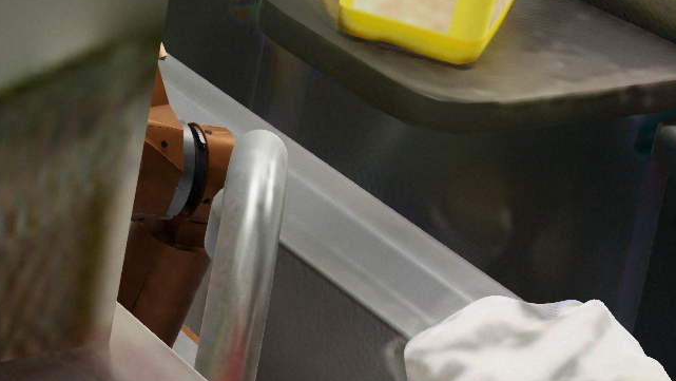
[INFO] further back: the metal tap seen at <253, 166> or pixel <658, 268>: pixel <658, 268>
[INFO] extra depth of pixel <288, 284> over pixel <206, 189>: 0.8 ft
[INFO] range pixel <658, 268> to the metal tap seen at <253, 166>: 4.6 ft
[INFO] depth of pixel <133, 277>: 3.6 ft
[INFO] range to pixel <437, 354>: 4.0 ft
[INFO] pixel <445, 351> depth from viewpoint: 4.0 ft
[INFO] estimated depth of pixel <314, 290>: 4.2 ft
